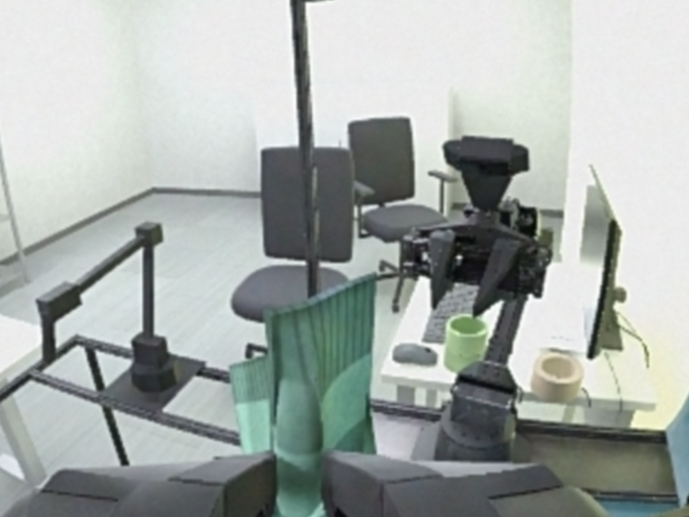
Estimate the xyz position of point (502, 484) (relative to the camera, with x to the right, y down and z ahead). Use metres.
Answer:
(0.022, 0.031, 0.065)

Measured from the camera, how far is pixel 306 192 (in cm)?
87.1

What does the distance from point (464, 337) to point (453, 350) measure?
0.045 meters

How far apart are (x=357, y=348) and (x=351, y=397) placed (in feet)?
0.064

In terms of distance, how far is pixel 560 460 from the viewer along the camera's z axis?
0.841m

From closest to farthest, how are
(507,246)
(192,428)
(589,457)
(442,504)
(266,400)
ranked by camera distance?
(442,504)
(266,400)
(507,246)
(589,457)
(192,428)

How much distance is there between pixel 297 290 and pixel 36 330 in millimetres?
1039

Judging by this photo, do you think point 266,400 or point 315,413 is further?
point 266,400

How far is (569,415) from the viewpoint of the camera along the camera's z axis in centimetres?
174.3

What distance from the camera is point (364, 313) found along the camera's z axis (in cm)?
20.1

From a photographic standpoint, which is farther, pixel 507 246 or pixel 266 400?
pixel 507 246

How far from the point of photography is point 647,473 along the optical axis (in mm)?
778

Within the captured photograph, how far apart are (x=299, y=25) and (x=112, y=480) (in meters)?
0.799

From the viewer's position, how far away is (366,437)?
8.34 inches

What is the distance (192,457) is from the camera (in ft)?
6.011

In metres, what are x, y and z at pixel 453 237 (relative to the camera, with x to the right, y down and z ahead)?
(0.109, -0.021, 0.516)

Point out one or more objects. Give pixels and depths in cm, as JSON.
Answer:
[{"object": "screen", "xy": [598, 333], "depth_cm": 99.4}]

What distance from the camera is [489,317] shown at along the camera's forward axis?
1336mm
